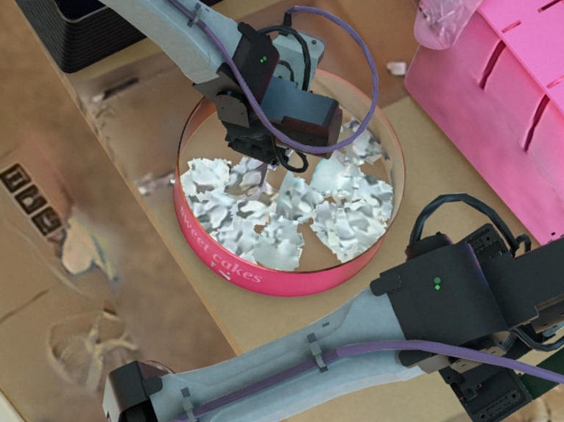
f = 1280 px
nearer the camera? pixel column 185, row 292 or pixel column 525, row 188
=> Pixel column 525, row 188.
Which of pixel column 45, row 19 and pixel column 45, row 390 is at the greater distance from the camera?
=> Pixel column 45, row 390.
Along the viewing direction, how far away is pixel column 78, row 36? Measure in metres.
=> 1.53 metres.
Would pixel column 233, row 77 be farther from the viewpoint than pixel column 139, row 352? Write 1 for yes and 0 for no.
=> 0
